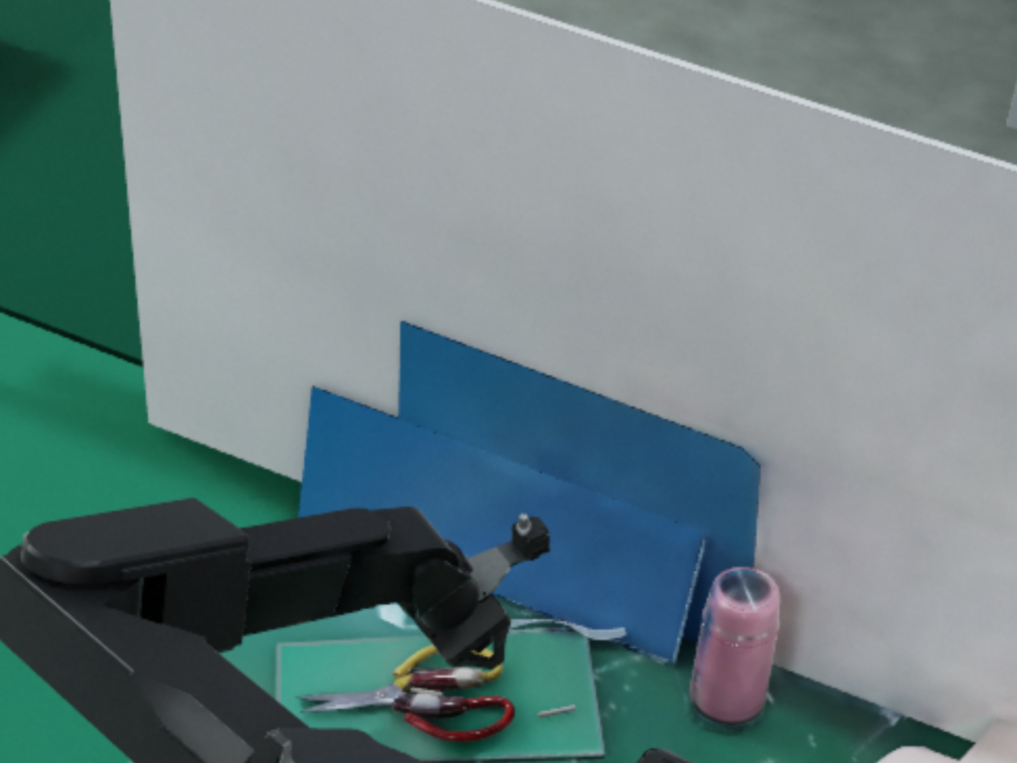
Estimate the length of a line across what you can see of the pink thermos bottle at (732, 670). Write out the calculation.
Actual size ≈ 7.2 cm
Edges: (694, 663), (768, 677)
Apparent size = sqrt((768 - 694)^2 + (677 - 663)^2) = 75 px
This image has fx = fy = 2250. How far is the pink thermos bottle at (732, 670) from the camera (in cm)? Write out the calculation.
Depth = focal length * actual size / apparent size = 2250 * 7.2 / 75 = 216.0 cm
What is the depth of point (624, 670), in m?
2.191
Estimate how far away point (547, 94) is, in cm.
187.8
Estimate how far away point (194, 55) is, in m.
2.020
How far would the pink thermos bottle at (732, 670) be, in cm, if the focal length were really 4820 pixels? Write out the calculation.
Depth = focal length * actual size / apparent size = 4820 * 7.2 / 75 = 462.7 cm
